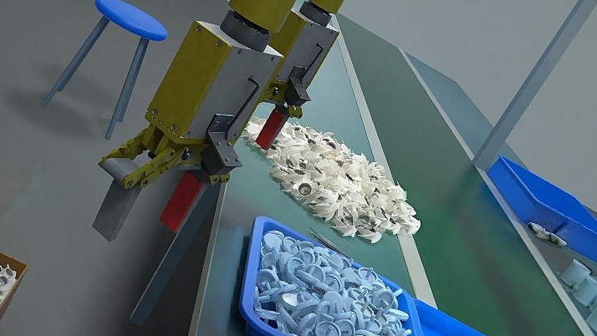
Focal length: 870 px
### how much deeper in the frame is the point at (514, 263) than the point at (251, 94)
1.16m

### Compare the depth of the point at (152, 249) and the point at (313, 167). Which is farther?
The point at (152, 249)

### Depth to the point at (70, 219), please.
2.66m

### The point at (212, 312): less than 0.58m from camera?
No

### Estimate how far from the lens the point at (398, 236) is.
1.61m

